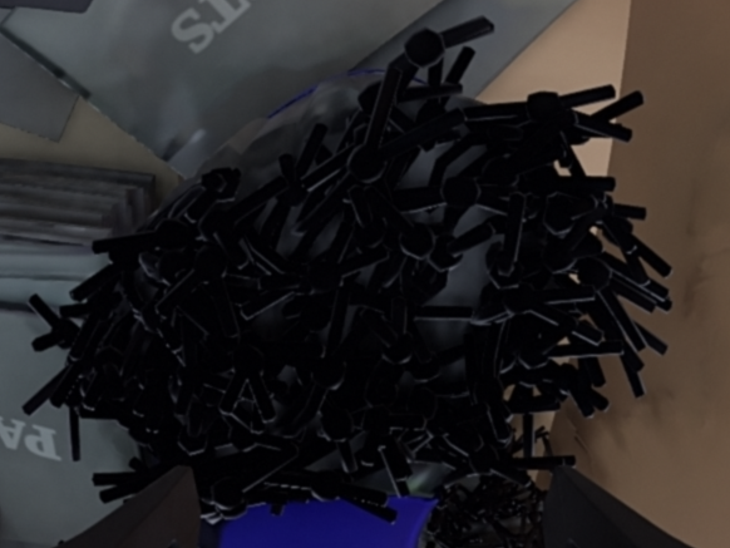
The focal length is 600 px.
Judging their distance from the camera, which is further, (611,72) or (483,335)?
(611,72)

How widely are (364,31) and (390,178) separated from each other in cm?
17.4

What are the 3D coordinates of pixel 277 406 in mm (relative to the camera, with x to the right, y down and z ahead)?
(-24, 37, 163)

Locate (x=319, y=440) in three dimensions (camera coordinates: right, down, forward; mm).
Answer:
(-13, 46, 162)

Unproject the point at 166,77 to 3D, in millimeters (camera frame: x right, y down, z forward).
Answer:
(-92, -94, 261)

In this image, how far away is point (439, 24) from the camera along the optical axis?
0.308 meters

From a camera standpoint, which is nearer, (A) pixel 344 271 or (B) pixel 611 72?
(A) pixel 344 271

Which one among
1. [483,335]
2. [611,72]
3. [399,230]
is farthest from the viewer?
[611,72]

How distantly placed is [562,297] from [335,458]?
0.261 feet

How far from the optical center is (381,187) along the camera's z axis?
0.453 ft

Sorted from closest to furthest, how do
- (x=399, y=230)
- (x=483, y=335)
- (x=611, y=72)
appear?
(x=399, y=230), (x=483, y=335), (x=611, y=72)

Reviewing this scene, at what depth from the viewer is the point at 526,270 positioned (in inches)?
5.88

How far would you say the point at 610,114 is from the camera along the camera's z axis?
134 mm

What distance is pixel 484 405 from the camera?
0.463ft

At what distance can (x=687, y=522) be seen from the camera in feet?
0.975

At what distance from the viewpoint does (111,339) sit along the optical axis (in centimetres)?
14.7

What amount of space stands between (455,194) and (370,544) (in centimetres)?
11.4

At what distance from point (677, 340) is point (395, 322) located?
0.800ft

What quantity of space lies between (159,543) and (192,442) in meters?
0.060

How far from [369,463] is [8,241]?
0.157m

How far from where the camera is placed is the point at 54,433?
0.791ft

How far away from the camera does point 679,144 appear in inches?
11.90
